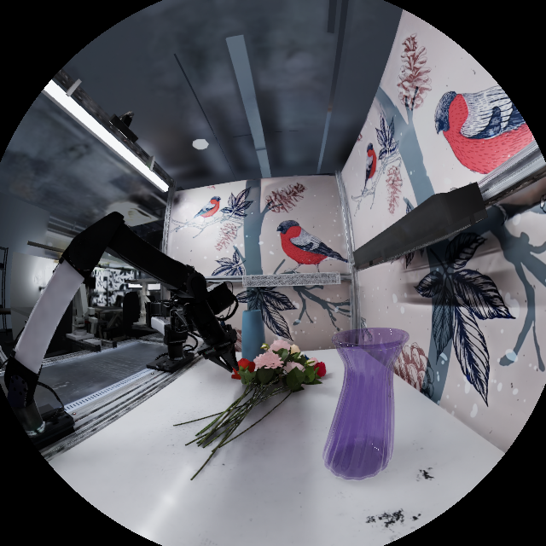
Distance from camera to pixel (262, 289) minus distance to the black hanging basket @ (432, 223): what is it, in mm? 810 millimeters
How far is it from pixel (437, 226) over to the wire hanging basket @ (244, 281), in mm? 817 millimeters
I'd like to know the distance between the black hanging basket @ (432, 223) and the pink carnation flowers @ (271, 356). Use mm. 475 millimeters
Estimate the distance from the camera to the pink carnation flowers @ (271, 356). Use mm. 515 millimeters
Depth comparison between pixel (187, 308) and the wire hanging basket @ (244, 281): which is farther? the wire hanging basket @ (244, 281)
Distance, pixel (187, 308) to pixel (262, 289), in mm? 593 millimeters
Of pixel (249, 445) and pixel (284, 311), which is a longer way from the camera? pixel (284, 311)
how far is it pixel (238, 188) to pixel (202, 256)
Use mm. 435 millimeters
